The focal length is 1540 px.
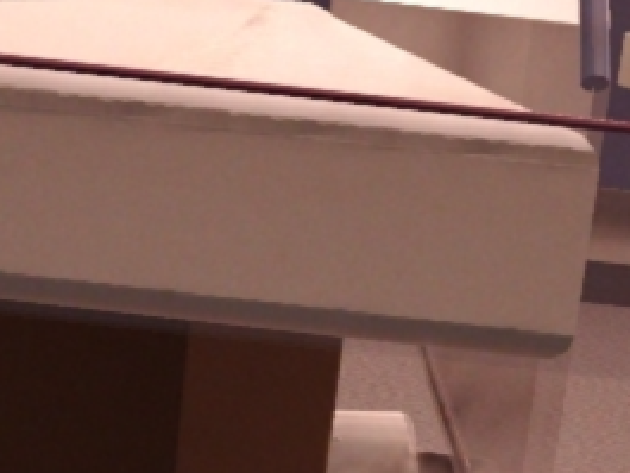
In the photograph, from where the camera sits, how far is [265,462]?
0.074m

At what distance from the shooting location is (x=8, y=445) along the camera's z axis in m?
0.108

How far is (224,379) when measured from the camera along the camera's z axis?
0.073m

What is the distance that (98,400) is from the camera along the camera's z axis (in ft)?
0.353

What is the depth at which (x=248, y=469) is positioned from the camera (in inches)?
2.92

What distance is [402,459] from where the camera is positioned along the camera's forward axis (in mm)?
164

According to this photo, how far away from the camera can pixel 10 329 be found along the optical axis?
0.350 ft
